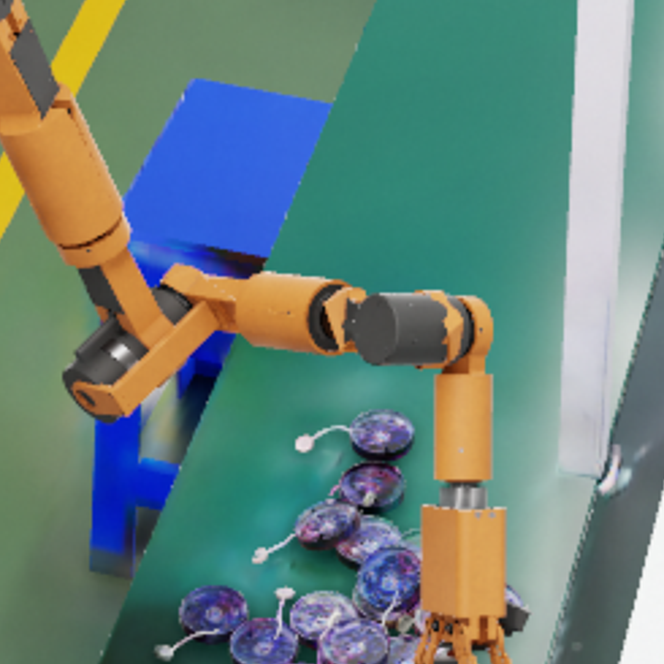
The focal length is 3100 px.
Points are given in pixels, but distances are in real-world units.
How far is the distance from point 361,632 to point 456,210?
612 millimetres

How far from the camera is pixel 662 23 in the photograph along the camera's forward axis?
344.0cm

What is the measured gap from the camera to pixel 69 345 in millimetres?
4246

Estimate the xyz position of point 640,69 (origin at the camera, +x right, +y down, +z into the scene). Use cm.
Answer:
(33.8, -28.8, 337.8)

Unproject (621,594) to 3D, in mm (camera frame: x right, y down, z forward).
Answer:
(264, 240, 2814)

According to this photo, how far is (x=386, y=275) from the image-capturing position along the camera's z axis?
10.275 feet

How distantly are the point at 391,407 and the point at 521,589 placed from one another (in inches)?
10.49

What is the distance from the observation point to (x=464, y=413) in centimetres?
233.3

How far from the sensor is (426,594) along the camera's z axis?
236.9 cm

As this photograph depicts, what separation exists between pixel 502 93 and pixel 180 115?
537mm

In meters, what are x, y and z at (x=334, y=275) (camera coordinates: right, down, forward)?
(0.003, -0.058, 3.133)

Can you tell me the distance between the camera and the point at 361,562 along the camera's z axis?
2.820m

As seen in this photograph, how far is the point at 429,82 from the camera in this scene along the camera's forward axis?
336.5 centimetres

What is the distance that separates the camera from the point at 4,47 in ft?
7.632

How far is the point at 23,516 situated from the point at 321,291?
166.2cm

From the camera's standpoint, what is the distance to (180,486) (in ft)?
9.560
